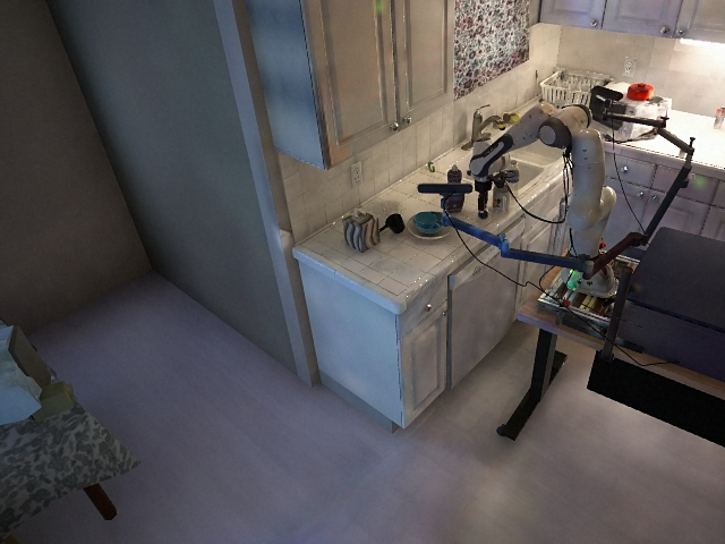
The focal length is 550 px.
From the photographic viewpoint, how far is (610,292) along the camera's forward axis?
7.111ft

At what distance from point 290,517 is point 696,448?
6.179 feet

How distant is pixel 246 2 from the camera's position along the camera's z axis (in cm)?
185.1

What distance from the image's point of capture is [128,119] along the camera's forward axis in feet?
9.650

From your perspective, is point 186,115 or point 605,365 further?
point 186,115

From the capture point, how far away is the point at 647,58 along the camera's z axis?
326.6cm

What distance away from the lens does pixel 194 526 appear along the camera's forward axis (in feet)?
7.980

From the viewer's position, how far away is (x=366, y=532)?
2349 mm

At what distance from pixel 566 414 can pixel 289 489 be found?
4.611 feet

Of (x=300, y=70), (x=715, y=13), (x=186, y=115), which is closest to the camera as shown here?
(x=300, y=70)

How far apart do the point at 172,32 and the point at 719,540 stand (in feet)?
9.815

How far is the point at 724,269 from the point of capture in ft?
6.510

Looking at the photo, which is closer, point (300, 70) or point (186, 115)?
point (300, 70)

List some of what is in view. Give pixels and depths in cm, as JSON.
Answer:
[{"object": "striped wavy container", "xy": [355, 232], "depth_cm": 236.1}, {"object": "base cabinet door", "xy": [418, 393], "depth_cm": 256.4}, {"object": "drawer", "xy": [425, 302], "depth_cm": 227.6}]

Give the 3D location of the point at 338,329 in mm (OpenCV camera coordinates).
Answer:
(-114, 269, 2575)

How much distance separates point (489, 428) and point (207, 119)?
1956mm

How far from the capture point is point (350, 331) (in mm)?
2502

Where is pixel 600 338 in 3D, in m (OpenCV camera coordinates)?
(0.887, 0.247, 2.039)
